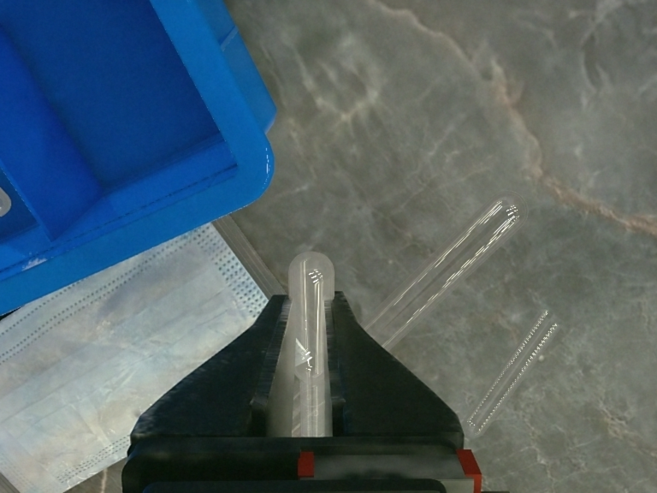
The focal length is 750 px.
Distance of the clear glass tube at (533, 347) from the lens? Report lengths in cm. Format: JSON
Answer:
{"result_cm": 34.4}
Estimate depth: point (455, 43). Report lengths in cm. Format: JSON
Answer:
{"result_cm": 29.9}
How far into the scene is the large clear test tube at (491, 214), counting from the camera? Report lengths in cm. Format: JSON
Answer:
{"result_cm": 31.3}
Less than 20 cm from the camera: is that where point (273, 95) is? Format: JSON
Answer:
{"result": false}
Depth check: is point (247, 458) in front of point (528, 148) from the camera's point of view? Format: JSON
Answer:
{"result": true}
